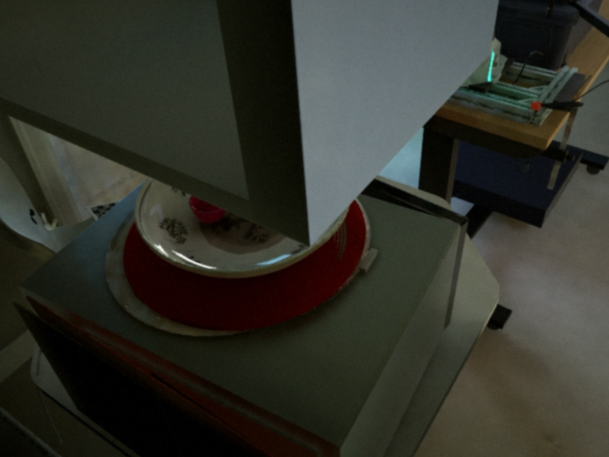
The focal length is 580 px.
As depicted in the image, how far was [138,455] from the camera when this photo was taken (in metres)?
0.981

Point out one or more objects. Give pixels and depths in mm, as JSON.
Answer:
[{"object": "round placemat", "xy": [120, 237], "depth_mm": 926}]

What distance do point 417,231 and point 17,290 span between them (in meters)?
1.523

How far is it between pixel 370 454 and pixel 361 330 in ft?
0.640

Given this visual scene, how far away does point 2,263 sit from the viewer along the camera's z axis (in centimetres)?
183.2

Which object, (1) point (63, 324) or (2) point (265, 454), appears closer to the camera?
(2) point (265, 454)

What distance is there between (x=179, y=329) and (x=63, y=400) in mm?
440

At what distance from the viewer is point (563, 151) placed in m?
1.505

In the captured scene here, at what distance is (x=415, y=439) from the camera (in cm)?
97.4

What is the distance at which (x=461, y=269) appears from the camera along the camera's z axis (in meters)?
1.254

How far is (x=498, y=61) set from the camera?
1640mm

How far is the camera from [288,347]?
757 mm

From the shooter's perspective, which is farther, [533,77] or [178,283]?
[533,77]

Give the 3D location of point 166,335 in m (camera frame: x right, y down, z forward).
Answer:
(-0.188, 0.145, 0.784)

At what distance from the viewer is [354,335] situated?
0.766 m

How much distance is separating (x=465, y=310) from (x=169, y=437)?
0.648m

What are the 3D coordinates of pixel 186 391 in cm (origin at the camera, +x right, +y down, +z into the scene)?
(-16.1, 22.2, 78.8)

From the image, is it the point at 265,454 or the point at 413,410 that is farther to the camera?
the point at 413,410
